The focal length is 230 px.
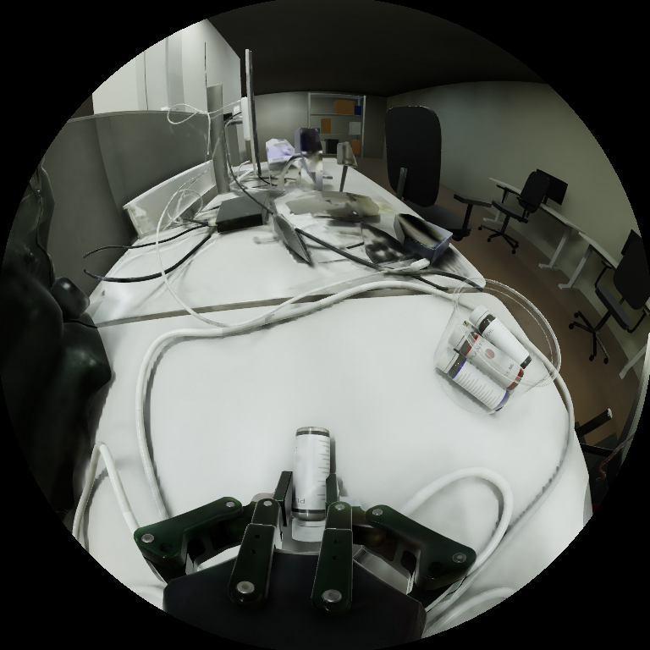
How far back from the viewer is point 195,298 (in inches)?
10.68

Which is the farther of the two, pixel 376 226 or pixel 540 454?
pixel 376 226

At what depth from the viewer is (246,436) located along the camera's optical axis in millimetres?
158

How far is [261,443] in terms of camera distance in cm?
15.5

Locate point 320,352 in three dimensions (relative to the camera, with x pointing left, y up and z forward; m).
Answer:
(0.004, -0.026, 0.215)

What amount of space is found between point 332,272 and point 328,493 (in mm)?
261

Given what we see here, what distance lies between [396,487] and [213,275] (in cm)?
34.0

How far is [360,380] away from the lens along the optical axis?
0.20 metres

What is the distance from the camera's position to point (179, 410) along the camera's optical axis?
6.61 inches

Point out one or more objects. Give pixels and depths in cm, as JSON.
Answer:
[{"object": "flat black box", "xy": [235, 208], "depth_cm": 44.1}, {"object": "container", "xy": [493, 388], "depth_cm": 13.1}, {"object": "small bottle", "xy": [308, 470], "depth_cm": 11.9}, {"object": "white power cable", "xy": [407, 509], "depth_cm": 9.0}]

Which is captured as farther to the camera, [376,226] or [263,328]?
[376,226]

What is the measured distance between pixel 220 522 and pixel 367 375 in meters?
0.16

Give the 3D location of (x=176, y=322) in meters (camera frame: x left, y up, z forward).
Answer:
(0.185, 0.003, 0.241)

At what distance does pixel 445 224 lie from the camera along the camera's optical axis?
1.09 m

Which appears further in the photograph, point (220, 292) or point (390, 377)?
point (220, 292)

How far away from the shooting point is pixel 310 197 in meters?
0.47

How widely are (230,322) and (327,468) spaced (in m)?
0.19

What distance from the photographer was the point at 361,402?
180 mm
